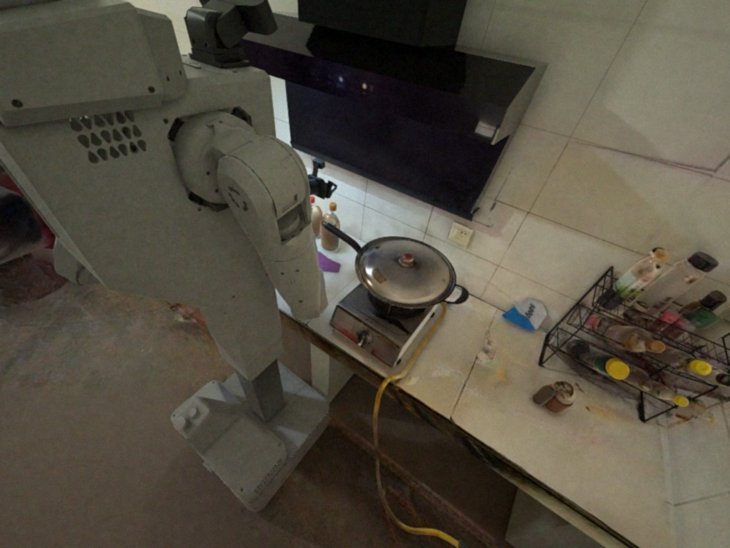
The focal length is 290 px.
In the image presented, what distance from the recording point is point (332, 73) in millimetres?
820

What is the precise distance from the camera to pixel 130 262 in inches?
19.22

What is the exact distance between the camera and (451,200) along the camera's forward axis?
3.516 feet

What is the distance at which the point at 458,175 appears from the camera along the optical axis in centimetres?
100.8

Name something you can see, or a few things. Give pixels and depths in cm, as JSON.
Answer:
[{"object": "steel wok lid", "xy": [385, 272], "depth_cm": 99.6}, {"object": "steel gas stove", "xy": [363, 325], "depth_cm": 103.1}, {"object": "green sauce bottle", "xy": [711, 299], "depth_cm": 79.7}, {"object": "yellow gas hose", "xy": [446, 537], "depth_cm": 87.9}, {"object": "black wire spice rack", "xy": [601, 278], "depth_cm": 98.6}, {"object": "tall clear container", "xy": [664, 291], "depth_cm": 85.3}]

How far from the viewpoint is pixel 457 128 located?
0.718 metres

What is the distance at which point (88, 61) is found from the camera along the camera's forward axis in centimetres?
31.5

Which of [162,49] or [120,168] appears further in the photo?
[120,168]

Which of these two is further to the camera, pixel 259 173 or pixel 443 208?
pixel 443 208

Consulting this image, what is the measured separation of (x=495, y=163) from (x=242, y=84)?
750 millimetres

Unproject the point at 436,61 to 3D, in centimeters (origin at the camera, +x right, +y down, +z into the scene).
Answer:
(18.2, -53.9, 74.4)

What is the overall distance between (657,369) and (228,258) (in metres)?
1.450

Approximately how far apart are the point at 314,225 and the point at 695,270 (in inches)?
52.63

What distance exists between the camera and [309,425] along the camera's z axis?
1.349m

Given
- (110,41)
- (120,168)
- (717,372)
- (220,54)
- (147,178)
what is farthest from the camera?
(717,372)

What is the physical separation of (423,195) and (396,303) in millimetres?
458

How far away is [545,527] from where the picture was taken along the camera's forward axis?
1084mm

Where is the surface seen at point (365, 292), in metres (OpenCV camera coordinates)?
(0.001, 0.070, 1.134)
